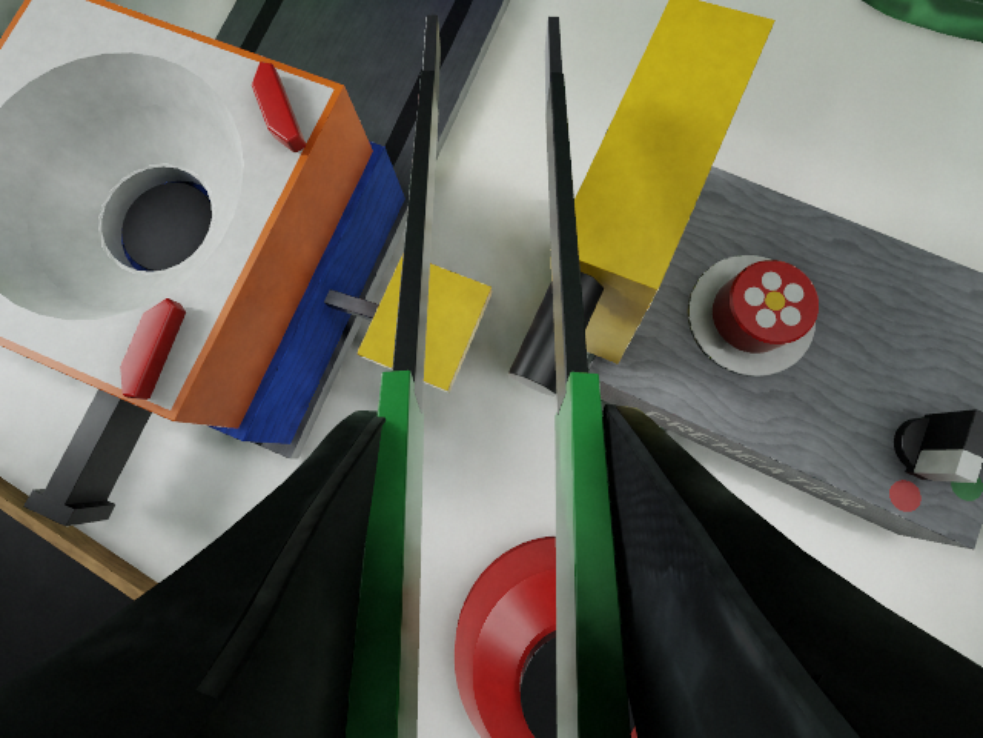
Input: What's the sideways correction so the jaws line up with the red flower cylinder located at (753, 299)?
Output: right: 10.8 centimetres
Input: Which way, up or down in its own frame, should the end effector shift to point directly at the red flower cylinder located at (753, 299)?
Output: down
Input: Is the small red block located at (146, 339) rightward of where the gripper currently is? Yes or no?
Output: no
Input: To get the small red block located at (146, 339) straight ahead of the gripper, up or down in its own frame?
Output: down
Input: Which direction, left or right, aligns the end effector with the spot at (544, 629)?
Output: right
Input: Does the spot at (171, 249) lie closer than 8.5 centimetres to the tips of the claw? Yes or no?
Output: no
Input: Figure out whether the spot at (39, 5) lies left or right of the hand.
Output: left
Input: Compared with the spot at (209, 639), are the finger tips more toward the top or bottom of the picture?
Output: top
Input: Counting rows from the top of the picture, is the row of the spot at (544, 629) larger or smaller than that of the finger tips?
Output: larger
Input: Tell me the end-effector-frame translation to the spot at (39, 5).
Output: left: 17.8 centimetres; up: 8.1 centimetres; forward: 17.9 centimetres
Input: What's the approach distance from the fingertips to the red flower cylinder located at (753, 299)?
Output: 13.0 centimetres
